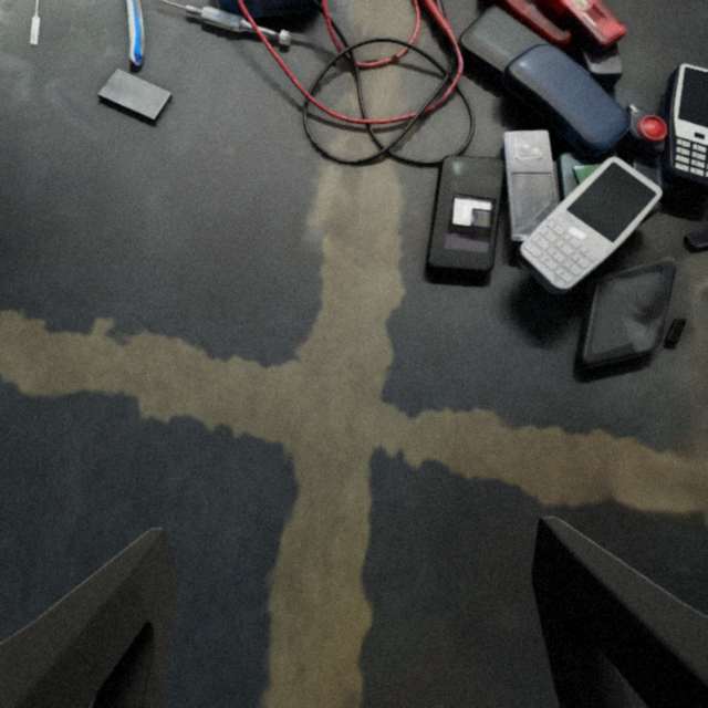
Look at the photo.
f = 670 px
1. Quick one: point (x=431, y=325) or point (x=642, y=22), which is farther out from the camera?
Options: point (x=431, y=325) | point (x=642, y=22)
point (x=642, y=22)
2. Which of the two, point (x=298, y=684) or point (x=382, y=230), is further from the camera?
Options: point (x=298, y=684) | point (x=382, y=230)
point (x=382, y=230)
3. How far away from the viewer does the silver candy bar phone seen at (x=597, y=210) sit?
Options: 321.2 cm | 176.3 cm | 53.2 cm | 96.8 cm
53.2 cm
4. please estimate depth for the narrow red phone seen at (x=587, y=14)
Options: 59.4 cm | 109.4 cm
59.4 cm
